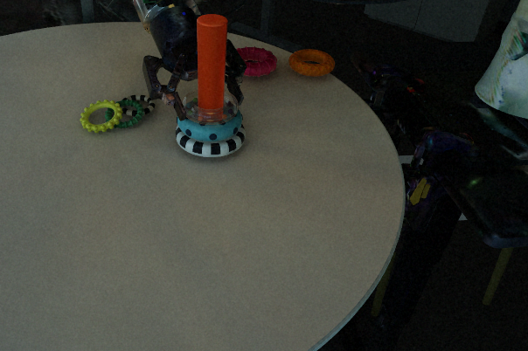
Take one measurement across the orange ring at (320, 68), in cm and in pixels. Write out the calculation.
True size ≈ 8.8 cm
Edge pixels: (288, 62), (334, 62)
Apparent size = 334 - 288 = 46 px
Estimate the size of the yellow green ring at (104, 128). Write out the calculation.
True size ≈ 6.8 cm
Edge pixels: (81, 123), (122, 108)
Apparent size = √((122 - 81)² + (123 - 108)²) = 44 px
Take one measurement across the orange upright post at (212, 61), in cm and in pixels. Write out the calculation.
True size ≈ 3.7 cm
Edge pixels: (197, 61), (225, 61)
Apparent size = 225 - 197 = 28 px
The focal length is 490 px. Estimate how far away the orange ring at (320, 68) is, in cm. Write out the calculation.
Distance from the camera = focal length × true size / apparent size = 490 × 8.8 / 46 = 93.7 cm
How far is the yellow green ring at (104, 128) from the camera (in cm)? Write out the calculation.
Distance from the camera = focal length × true size / apparent size = 490 × 6.8 / 44 = 75.7 cm
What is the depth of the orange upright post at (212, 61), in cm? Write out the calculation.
Distance from the camera = focal length × true size / apparent size = 490 × 3.7 / 28 = 64.8 cm
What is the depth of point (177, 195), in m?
0.647
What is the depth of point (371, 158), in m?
0.722
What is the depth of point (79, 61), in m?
0.953
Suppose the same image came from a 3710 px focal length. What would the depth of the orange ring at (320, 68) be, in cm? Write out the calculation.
Distance from the camera = focal length × true size / apparent size = 3710 × 8.8 / 46 = 709.7 cm
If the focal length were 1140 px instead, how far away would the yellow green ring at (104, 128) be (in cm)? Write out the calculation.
Distance from the camera = focal length × true size / apparent size = 1140 × 6.8 / 44 = 176.2 cm
